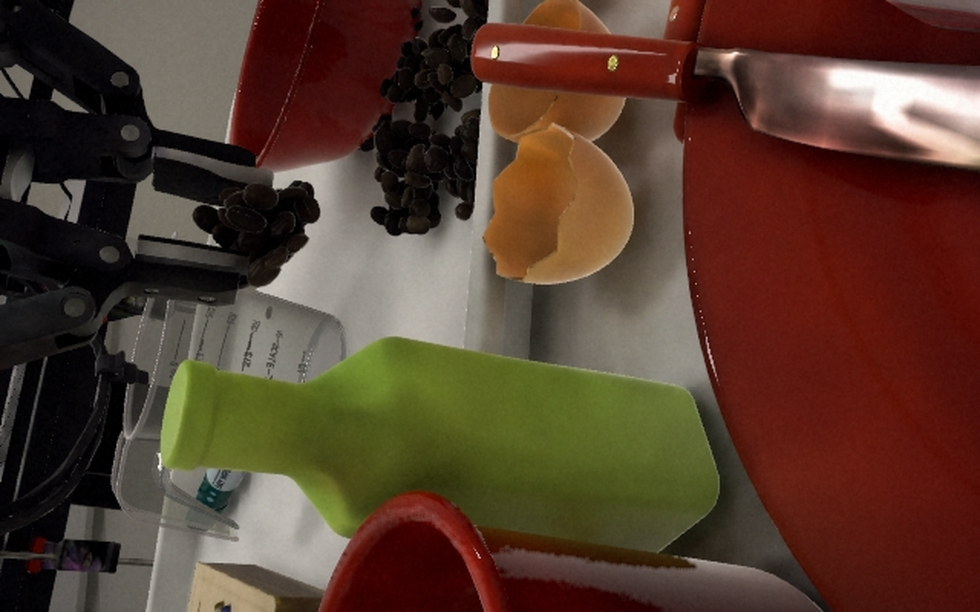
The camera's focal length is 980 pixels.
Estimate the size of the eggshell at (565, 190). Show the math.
True size ≈ 4.1 cm
Edges: (547, 284), (577, 133)
Apparent size = √((577 - 547)² + (284 - 133)²) = 154 px
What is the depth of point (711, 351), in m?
0.20
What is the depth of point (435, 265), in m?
0.39
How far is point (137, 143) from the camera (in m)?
0.30
